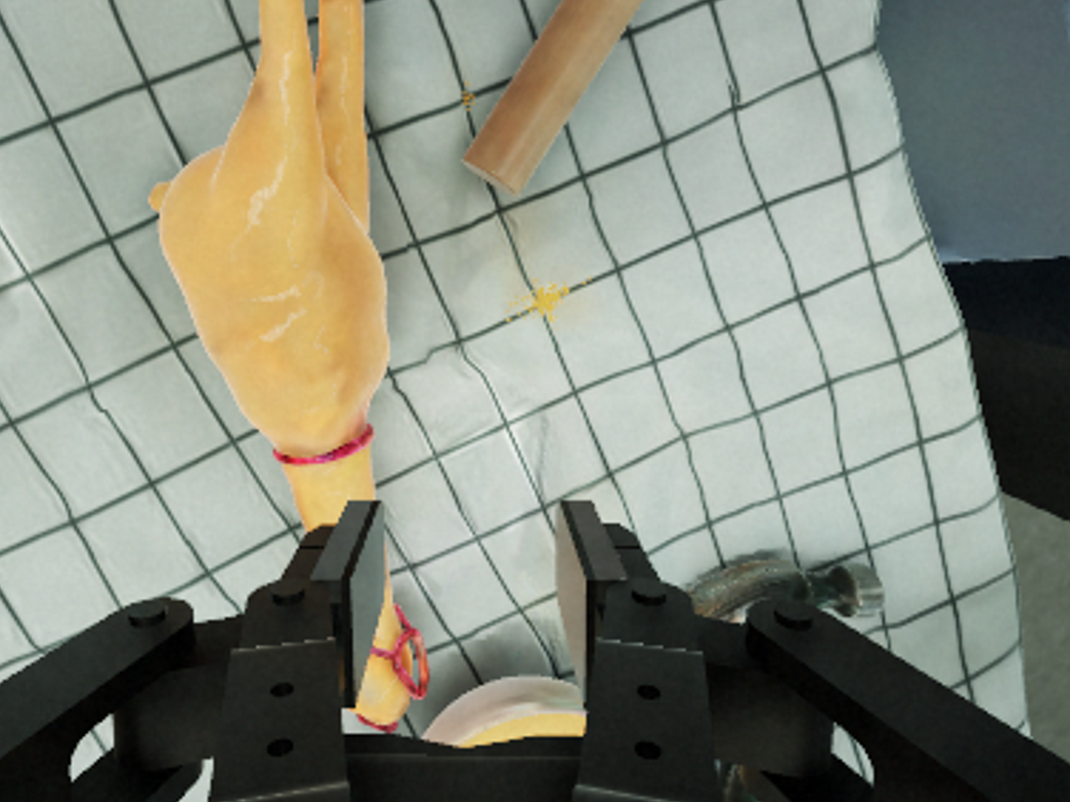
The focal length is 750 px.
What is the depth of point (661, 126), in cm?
31.9
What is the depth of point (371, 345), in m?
0.272
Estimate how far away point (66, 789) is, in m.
0.085
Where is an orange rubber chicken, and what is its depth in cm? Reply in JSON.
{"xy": [288, 189], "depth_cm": 22.8}
